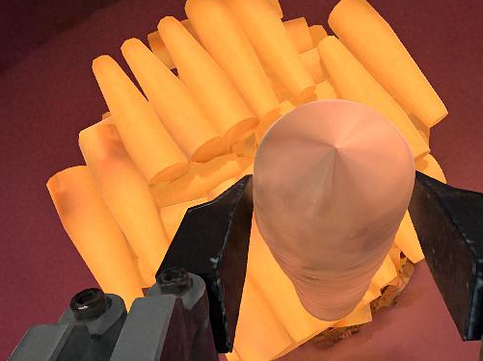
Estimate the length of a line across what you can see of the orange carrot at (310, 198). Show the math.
True size ≈ 4.4 cm
Endpoints: (252, 175), (396, 234)
Size in the image = sqrt((396 - 252)^2 + (234 - 175)^2) = 156 px
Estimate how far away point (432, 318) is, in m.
0.32
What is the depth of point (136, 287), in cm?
33.9
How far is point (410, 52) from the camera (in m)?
0.45
